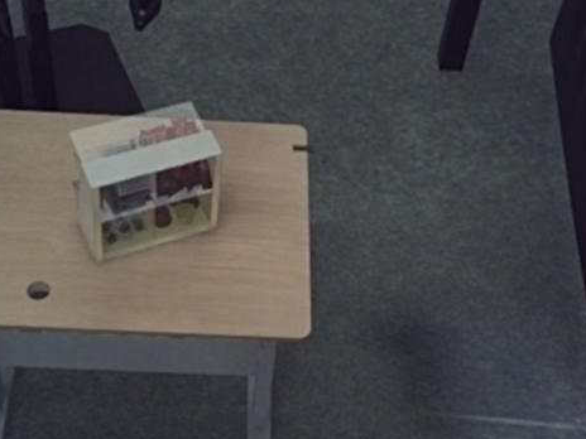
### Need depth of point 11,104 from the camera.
around 9.8 ft

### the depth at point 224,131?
around 8.2 ft

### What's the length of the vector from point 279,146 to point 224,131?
around 0.4 ft

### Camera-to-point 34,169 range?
around 7.8 ft

